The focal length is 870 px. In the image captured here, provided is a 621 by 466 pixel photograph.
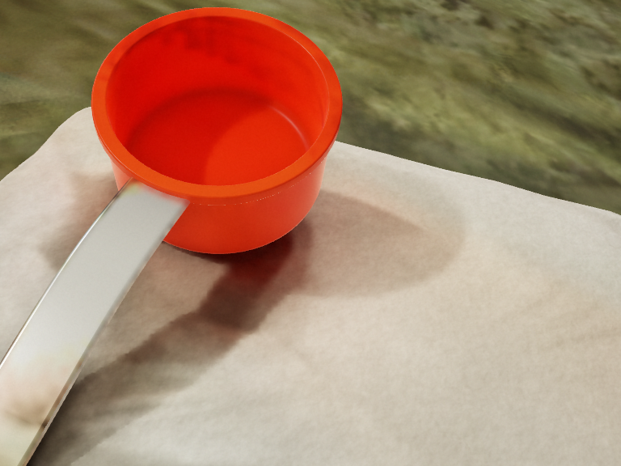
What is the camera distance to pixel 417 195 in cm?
25.6

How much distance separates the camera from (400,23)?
36.9cm

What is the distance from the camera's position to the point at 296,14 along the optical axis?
0.356 metres

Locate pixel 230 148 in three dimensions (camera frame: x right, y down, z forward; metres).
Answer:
(-0.021, -0.023, 0.233)

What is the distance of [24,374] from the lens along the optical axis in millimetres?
168

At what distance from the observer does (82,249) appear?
181 mm

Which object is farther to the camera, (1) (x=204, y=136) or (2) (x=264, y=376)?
(1) (x=204, y=136)

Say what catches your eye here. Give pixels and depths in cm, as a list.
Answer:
- red cup [231,86]: 24.2 cm

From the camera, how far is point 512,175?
299 millimetres

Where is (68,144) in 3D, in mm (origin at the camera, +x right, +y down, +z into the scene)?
(-67, -25, 243)

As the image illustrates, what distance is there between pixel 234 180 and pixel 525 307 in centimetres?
8.3

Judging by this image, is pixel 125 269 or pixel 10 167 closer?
pixel 125 269

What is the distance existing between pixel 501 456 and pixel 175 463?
0.071 meters

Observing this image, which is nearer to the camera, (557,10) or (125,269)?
(125,269)

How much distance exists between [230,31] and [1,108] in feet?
0.289

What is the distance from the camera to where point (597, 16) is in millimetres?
417

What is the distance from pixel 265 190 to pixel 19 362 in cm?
6.3

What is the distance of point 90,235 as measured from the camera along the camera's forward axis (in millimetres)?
183
